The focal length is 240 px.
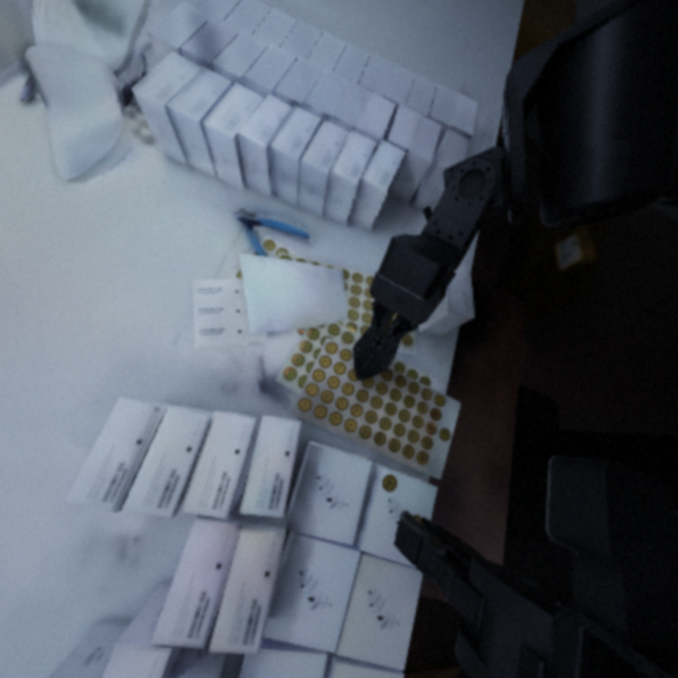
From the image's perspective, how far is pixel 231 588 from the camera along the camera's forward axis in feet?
0.725

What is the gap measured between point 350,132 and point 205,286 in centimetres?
36.6

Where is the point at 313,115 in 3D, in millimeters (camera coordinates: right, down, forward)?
(-41, -364, 440)

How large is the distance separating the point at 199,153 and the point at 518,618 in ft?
2.104

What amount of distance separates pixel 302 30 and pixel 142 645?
88.8 centimetres

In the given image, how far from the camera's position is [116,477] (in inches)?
9.20

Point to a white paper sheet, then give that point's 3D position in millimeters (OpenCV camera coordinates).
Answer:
(288,307), at (-83, -48, 412)

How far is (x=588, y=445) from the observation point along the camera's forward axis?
24.05 inches

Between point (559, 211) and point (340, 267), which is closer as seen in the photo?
point (559, 211)

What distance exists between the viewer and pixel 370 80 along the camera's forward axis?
1.635 feet

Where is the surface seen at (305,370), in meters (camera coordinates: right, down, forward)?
(-0.052, 0.055, 0.387)

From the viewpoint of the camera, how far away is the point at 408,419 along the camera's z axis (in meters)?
0.394

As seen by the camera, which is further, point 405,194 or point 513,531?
point 513,531

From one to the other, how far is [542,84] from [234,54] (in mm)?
480

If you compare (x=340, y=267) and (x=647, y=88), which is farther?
(x=340, y=267)

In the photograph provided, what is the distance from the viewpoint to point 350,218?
19.63 inches

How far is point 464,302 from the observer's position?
386 mm

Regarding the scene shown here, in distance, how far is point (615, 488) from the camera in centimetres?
11.1
